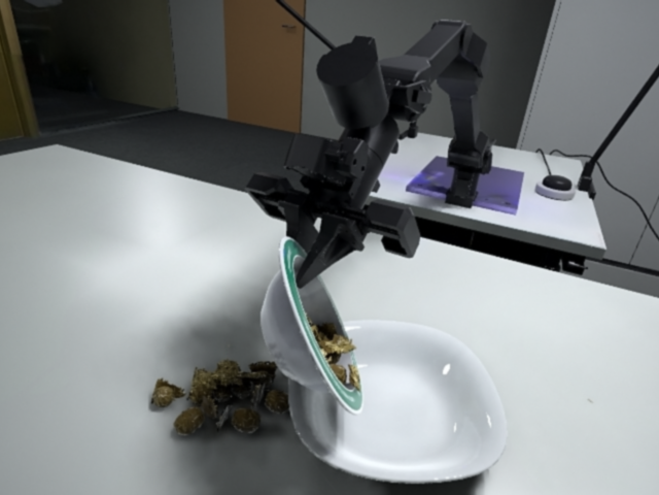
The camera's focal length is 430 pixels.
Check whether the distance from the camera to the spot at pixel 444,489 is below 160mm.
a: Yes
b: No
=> b
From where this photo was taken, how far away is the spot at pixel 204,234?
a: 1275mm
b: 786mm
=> b
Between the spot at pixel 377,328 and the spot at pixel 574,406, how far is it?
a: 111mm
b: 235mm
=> b
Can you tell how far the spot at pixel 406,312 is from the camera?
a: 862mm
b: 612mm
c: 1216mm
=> b
